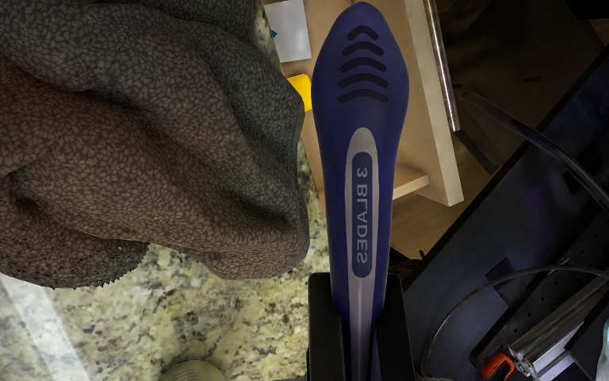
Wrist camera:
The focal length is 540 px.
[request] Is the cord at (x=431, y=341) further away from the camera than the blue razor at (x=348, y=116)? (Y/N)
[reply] Y
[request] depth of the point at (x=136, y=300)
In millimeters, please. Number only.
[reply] 374
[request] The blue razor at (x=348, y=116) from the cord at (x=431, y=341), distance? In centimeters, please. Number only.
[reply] 54
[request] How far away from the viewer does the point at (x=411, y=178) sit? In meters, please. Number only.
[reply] 0.53
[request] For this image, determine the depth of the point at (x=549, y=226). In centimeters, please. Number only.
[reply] 65
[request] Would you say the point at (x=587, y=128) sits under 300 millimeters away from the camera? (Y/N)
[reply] N
